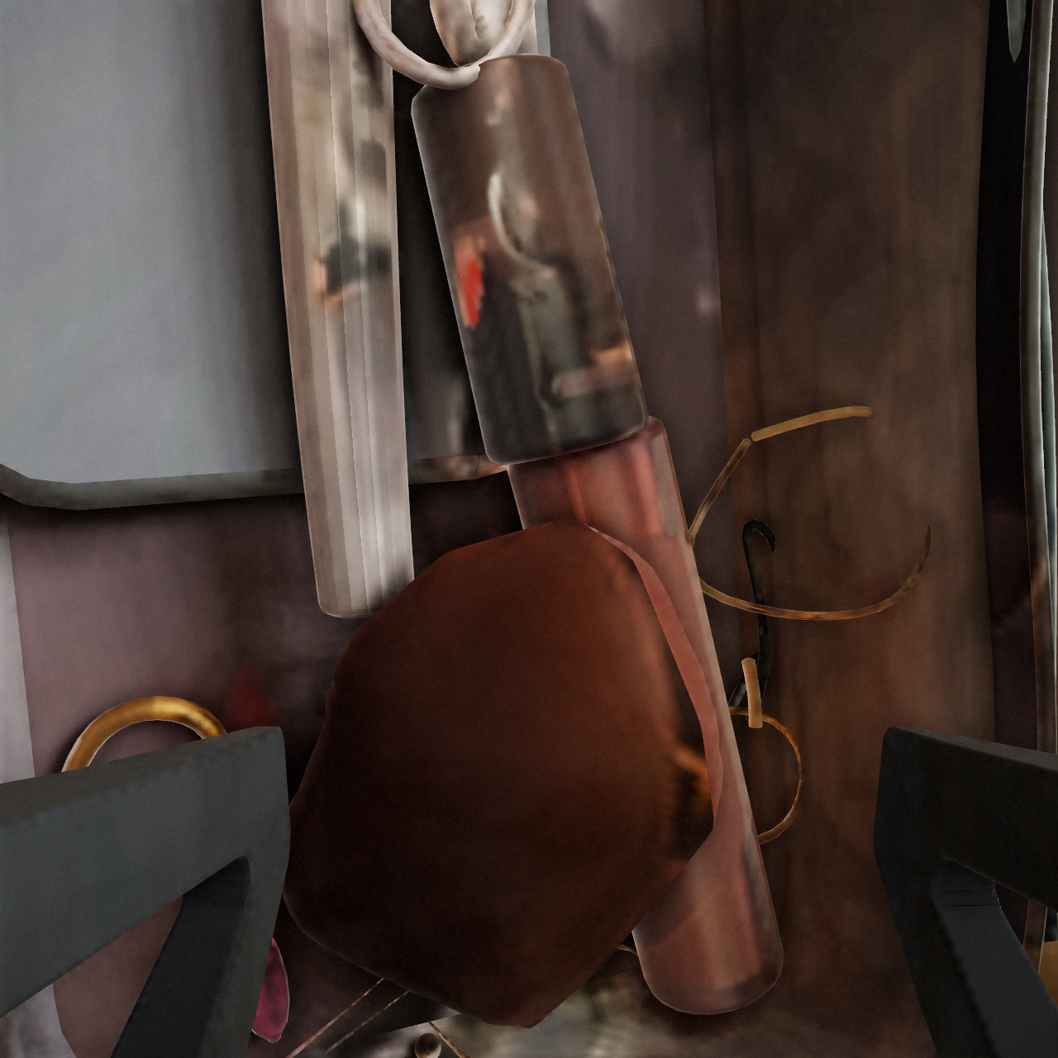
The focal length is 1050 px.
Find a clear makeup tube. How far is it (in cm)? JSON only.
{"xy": [330, 347], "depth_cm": 11.1}
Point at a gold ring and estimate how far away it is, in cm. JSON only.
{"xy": [84, 745], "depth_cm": 12.3}
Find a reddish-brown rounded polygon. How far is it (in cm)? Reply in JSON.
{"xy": [521, 712], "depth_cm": 10.6}
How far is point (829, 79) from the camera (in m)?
0.135
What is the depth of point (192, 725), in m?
0.129
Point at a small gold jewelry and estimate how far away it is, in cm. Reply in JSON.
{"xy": [755, 716], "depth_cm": 14.3}
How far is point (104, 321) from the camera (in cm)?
11.4
